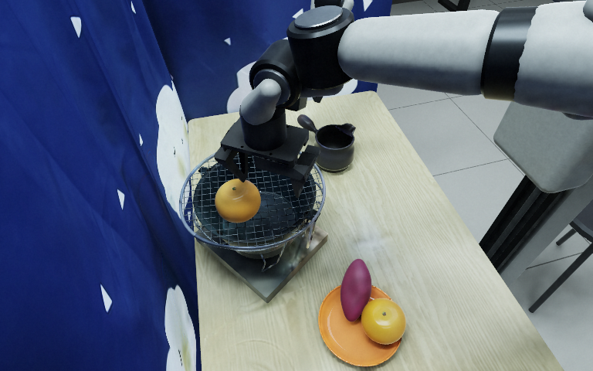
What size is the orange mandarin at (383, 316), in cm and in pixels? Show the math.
Actual span ≈ 7.4 cm
Edges: (383, 298), (383, 343)
Span in the image = 343 - 298 = 45 px
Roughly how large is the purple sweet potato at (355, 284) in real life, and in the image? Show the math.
Actual span ≈ 10.8 cm
Edges: (355, 259), (355, 320)
Span in the image = 320 - 259 = 61 px
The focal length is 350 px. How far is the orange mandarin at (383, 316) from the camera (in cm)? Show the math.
Distance from the camera = focal length × actual span / span in the image = 350 × 7.4 / 45 = 57.6 cm
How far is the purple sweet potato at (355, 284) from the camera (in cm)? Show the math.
Distance from the camera = focal length × actual span / span in the image = 350 × 10.8 / 61 = 62.0 cm
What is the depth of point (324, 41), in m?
0.310
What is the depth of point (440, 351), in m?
0.624
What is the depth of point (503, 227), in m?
0.936
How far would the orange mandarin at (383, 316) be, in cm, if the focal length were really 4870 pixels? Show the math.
Distance from the camera = focal length × actual span / span in the image = 4870 × 7.4 / 45 = 800.8 cm
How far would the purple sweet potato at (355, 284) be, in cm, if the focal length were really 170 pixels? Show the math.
Distance from the camera = focal length × actual span / span in the image = 170 × 10.8 / 61 = 30.1 cm
